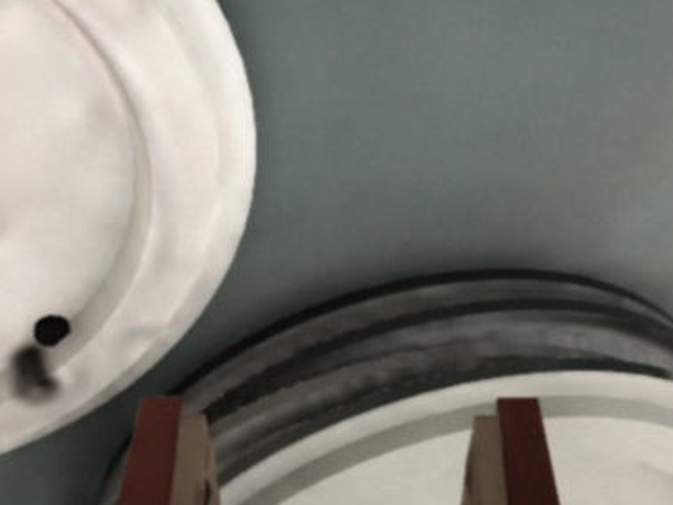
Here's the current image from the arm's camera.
Is point (120, 430) further away from the camera than point (380, 402)? Reply YES or NO.
=> YES
How far away does point (299, 473) sit from the point where this was shot (millimeters)?
=> 141
Say the depth of point (550, 312). I need it in millimeters.
=> 150
Which one's nearer, point (650, 260) or point (280, 27)?
=> point (280, 27)
Point (99, 36) is how far from the camera (millimeters)?
=> 113
I want to know how far point (120, 430) is from point (380, 402). I need it in millimeters.
=> 41
Quick check: how far is point (550, 312) from point (650, 260) (millimeters)?
=> 20
